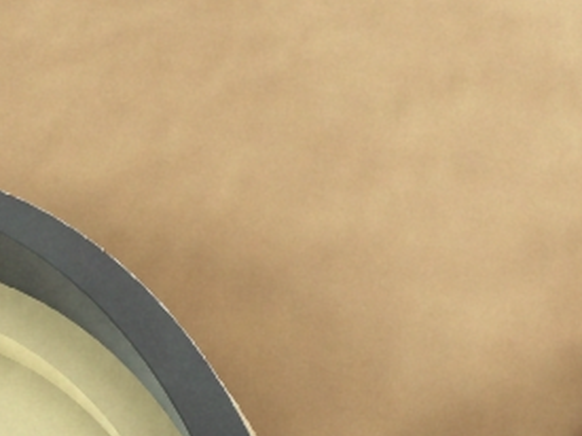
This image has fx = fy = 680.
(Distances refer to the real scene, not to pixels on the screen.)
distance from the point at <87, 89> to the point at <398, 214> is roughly three inches
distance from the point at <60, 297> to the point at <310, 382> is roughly two inches
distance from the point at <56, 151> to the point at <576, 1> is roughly seven inches
